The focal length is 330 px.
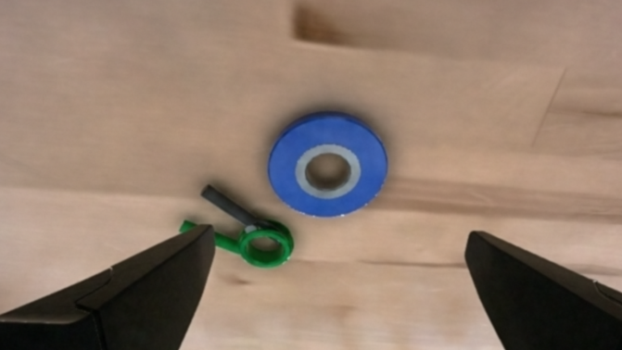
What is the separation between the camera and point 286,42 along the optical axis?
0.15 meters

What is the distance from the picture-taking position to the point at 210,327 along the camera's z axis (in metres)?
0.27

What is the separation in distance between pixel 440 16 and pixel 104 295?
15.5 cm

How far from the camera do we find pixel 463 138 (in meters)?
0.18

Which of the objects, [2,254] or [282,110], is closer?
[282,110]

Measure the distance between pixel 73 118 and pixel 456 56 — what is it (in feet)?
0.62

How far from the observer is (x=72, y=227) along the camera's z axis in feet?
0.69

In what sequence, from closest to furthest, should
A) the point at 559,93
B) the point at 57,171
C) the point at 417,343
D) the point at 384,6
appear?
the point at 384,6
the point at 559,93
the point at 57,171
the point at 417,343

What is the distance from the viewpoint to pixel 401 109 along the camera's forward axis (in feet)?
0.55

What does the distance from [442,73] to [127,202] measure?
0.19 metres

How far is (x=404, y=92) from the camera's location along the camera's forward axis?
163mm

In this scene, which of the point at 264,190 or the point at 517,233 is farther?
the point at 517,233

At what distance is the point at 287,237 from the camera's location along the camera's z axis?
20.8cm

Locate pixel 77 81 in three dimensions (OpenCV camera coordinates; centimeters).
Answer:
(-11.0, -4.4, 15.9)

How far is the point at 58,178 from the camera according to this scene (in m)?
0.19

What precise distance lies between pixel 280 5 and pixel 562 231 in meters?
0.22

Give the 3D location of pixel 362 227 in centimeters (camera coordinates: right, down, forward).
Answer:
(3.3, 3.3, 21.2)
